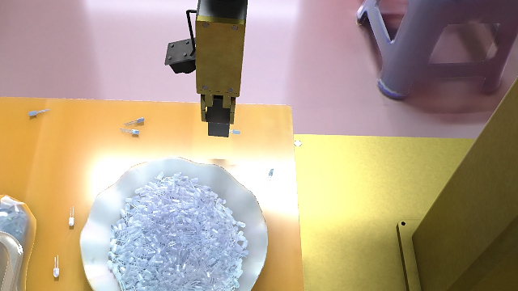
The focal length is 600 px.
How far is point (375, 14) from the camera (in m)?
1.460
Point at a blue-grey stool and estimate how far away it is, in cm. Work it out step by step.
Position in the image: (399, 65)
Endpoints: (379, 48), (512, 48)
Size in the image = 512 − 379 = 133 px
Physical size ≈ 29.4 cm
Distance from the camera = focal length × physical size ÷ size in the image = 600 × 29.4 ÷ 133 = 132.6 cm
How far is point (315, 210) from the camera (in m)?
0.925
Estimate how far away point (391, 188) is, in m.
0.958
